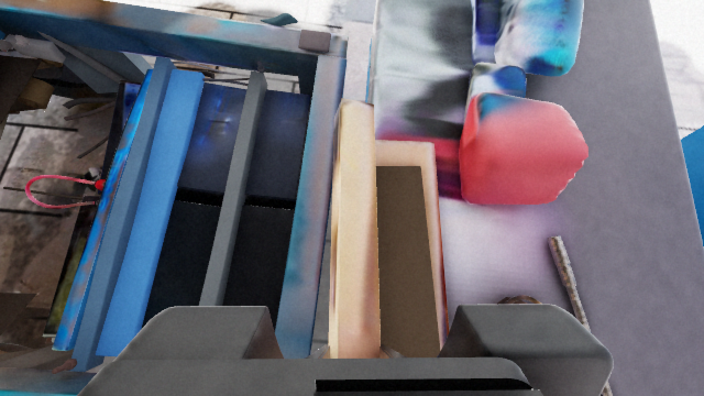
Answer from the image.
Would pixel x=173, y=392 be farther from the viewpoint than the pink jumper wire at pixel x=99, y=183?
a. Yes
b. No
b. No
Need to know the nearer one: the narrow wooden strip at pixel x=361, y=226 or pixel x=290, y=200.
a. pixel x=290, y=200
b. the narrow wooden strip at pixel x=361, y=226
b. the narrow wooden strip at pixel x=361, y=226
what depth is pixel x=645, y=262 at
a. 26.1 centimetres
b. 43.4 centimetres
a. 26.1 centimetres
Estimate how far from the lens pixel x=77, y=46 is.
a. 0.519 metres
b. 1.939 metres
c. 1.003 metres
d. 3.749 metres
a. 0.519 metres
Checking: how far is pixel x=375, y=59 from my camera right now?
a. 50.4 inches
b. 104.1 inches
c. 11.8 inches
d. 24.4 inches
c. 11.8 inches
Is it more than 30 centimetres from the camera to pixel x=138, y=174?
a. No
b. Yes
b. Yes
